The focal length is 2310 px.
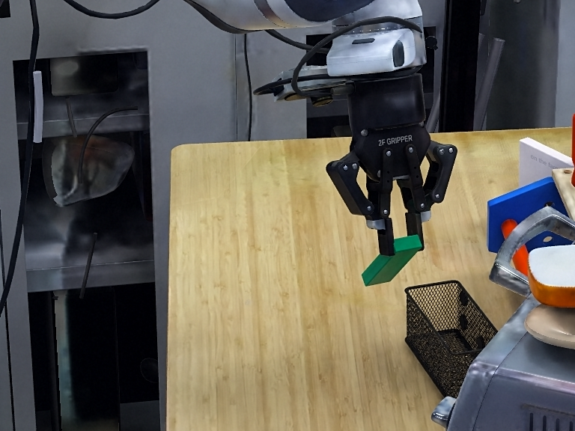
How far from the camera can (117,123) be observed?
3350 mm

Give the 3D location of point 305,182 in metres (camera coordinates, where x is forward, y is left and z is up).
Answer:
(2.746, -0.021, 0.039)

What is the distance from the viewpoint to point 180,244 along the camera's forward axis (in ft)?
8.571

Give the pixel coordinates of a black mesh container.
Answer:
[463, 295]

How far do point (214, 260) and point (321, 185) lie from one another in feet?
0.728

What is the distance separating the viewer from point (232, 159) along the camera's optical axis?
2811 mm

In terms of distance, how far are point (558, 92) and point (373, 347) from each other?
41.44 inches

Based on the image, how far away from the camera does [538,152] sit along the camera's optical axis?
8.458 feet

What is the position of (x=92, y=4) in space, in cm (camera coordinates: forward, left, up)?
(321.8, 27.1, 29.4)

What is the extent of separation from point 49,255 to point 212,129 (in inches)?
13.39

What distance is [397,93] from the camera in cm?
222.1

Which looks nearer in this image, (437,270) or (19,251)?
(437,270)

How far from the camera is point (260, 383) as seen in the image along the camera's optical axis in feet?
7.634

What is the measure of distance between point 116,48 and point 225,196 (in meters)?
0.597

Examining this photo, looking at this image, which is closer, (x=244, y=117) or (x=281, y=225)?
(x=281, y=225)

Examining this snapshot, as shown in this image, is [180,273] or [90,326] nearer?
[180,273]

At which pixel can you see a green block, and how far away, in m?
(388, 268), 2.296 m

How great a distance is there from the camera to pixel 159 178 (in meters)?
3.351

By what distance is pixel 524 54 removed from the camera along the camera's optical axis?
137.96 inches
